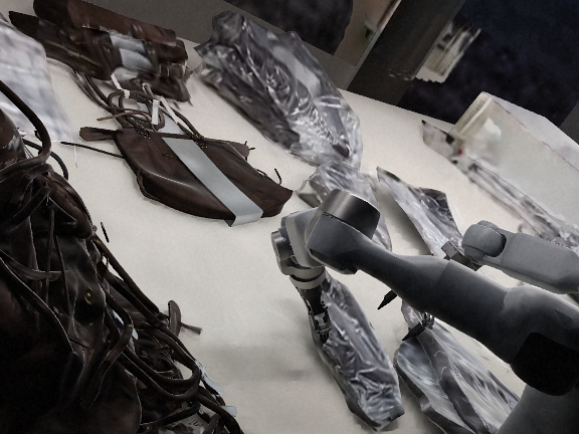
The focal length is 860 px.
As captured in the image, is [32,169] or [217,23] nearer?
[32,169]

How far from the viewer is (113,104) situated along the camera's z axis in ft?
7.878

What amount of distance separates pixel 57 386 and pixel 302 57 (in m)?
2.133

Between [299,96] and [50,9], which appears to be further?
[299,96]

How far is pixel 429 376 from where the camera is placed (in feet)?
6.631

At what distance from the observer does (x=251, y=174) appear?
2.466 m

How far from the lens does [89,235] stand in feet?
4.547

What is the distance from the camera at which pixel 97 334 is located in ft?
4.279

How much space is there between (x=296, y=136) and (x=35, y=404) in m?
1.809

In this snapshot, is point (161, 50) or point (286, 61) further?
point (286, 61)

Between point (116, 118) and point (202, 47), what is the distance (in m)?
0.676

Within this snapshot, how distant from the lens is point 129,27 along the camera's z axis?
8.687 ft

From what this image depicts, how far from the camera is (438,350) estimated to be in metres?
2.028

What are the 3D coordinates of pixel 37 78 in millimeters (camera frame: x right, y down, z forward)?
(-668, -367, 2310)

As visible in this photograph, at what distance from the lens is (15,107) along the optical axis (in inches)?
82.38

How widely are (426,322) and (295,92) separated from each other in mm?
1125

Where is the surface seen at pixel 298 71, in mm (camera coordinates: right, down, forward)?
(30, -501, 2972)
